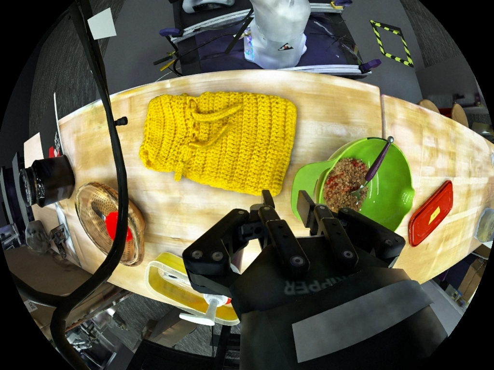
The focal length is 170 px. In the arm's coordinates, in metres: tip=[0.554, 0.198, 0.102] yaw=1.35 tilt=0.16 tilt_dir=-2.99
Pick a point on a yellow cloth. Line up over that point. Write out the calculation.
Yellow cloth: at (177, 127)
Going straight down, the gripper lands at: (273, 177)
Gap right in the picture: about -0.169 m
Gap up in the picture: about 0.088 m
Picture right, in the arm's axes = (cos(yaw), sin(yaw)) = (cos(1.35), sin(1.35)) = (0.219, 0.976)
Picture up, in the arm's axes = (-sin(yaw), cos(yaw)) = (-0.976, 0.219)
Move = gap right * picture right + gap up * picture up = -0.169 * (0.219, 0.976) + 0.088 * (-0.976, 0.219) = (-0.123, -0.146) m
Goal = tip + move = (0.554, 0.198) + (-0.123, -0.146) = (0.431, 0.052) m
Distance to move = sqrt((-0.123)^2 + (-0.146)^2) = 0.191 m
Lined up already (within 0.02 m)? 0.191 >= 0.02, so no
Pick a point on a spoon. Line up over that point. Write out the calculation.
Spoon: at (373, 169)
Going straight down, the gripper lands at: (273, 177)
Gap right in the picture: about 0.162 m
Gap up in the picture: about 0.027 m
Picture right, in the arm's axes = (cos(yaw), sin(yaw)) = (cos(1.35), sin(1.35)) = (0.219, 0.976)
Picture up, in the arm's axes = (-sin(yaw), cos(yaw)) = (-0.976, 0.219)
Move = gap right * picture right + gap up * picture up = 0.162 * (0.219, 0.976) + 0.027 * (-0.976, 0.219) = (0.009, 0.164) m
Goal = tip + move = (0.554, 0.198) + (0.009, 0.164) = (0.563, 0.362) m
Distance to move = sqrt(0.009^2 + 0.164^2) = 0.164 m
Lined up already (within 0.02 m)? 0.164 >= 0.02, so no
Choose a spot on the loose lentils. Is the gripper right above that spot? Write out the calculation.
Loose lentils: at (336, 175)
Going straight down, the gripper lands at: (273, 177)
Gap right in the picture: about 0.117 m
Gap up in the picture: about 0.009 m
Picture right, in the arm's axes = (cos(yaw), sin(yaw)) = (cos(1.35), sin(1.35)) = (0.219, 0.976)
Picture up, in the arm's axes = (-sin(yaw), cos(yaw)) = (-0.976, 0.219)
Move = gap right * picture right + gap up * picture up = 0.117 * (0.219, 0.976) + 0.009 * (-0.976, 0.219) = (0.017, 0.116) m
Goal = tip + move = (0.554, 0.198) + (0.017, 0.116) = (0.571, 0.314) m
Distance to move = sqrt(0.017^2 + 0.116^2) = 0.117 m
Lined up (within 0.02 m)? 0.117 >= 0.02, so no
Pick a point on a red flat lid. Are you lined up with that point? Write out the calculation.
Red flat lid: at (416, 231)
Going straight down, the gripper lands at: (273, 177)
Gap right in the picture: about 0.409 m
Gap up in the picture: about -0.129 m
Picture right, in the arm's axes = (cos(yaw), sin(yaw)) = (cos(1.35), sin(1.35)) = (0.219, 0.976)
Picture up, in the arm's axes = (-sin(yaw), cos(yaw)) = (-0.976, 0.219)
Move = gap right * picture right + gap up * picture up = 0.409 * (0.219, 0.976) + (-0.129) * (-0.976, 0.219) = (0.215, 0.371) m
Goal = tip + move = (0.554, 0.198) + (0.215, 0.371) = (0.769, 0.569) m
Distance to move = sqrt(0.215^2 + 0.371^2) = 0.429 m
Lined up (within 0.02 m)? 0.429 >= 0.02, so no
